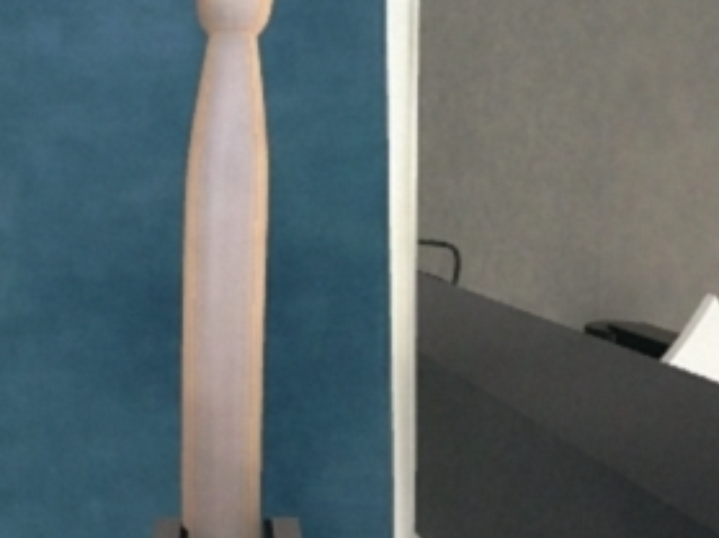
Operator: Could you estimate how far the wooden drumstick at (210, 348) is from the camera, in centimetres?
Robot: 14.8 centimetres
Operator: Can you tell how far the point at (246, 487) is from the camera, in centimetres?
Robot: 15.5 centimetres
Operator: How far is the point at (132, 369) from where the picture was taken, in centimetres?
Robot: 21.6 centimetres
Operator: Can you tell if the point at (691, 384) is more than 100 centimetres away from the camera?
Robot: nope
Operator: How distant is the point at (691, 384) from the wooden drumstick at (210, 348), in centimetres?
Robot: 45.4 centimetres
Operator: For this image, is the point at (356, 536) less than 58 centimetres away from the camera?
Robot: yep
